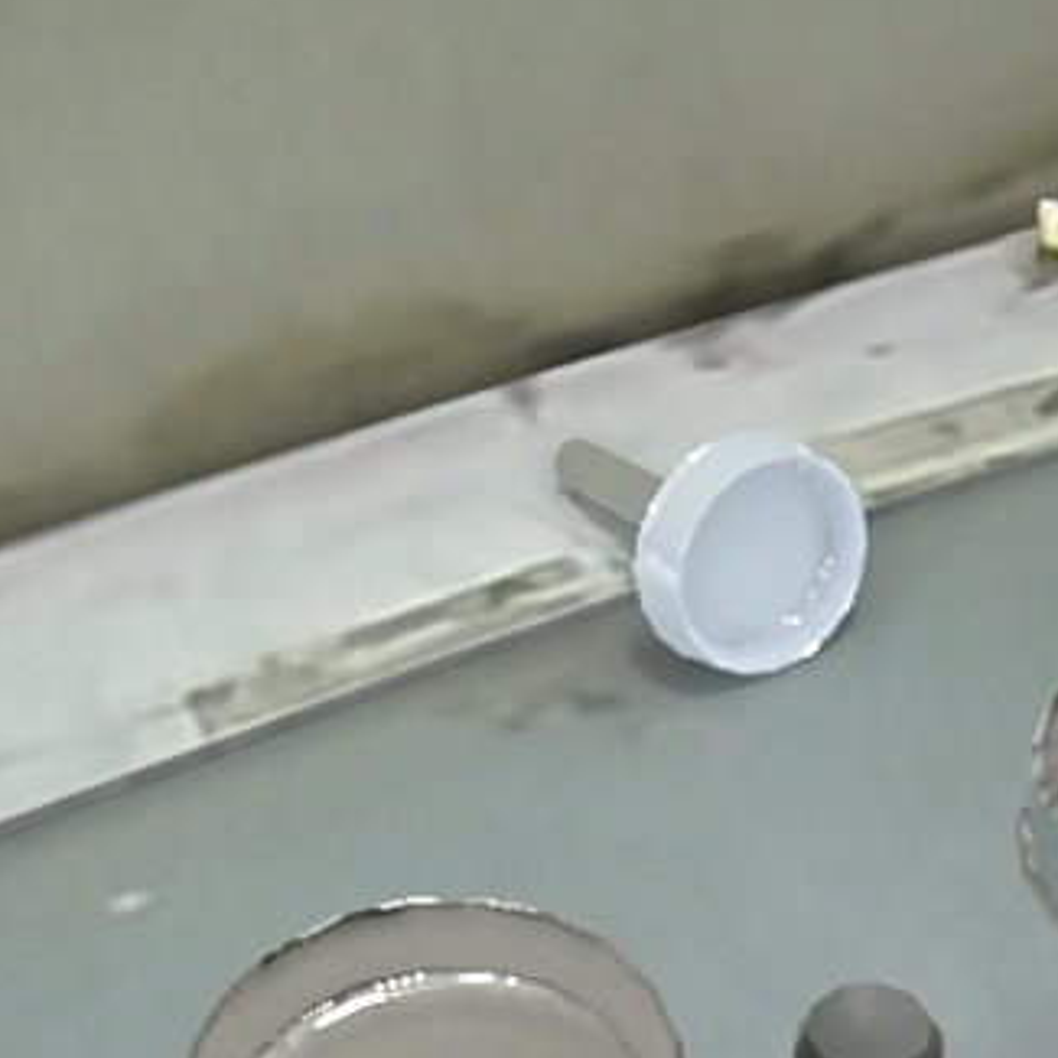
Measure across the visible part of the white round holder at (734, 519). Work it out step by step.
True size ~ 4.9 cm
Opposite edges: (707, 446), (718, 666)
Size in the image = sqrt((718 - 707)**2 + (666 - 446)**2) = 220 px
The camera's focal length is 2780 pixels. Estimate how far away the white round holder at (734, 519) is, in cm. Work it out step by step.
Depth = focal length * true size / size in the image = 2780 * 4.9 / 220 = 61.9 cm
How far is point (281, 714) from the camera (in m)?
0.620
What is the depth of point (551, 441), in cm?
70.0
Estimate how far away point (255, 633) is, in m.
0.645
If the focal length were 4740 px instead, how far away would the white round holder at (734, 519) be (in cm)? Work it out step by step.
Depth = focal length * true size / size in the image = 4740 * 4.9 / 220 = 105.6 cm
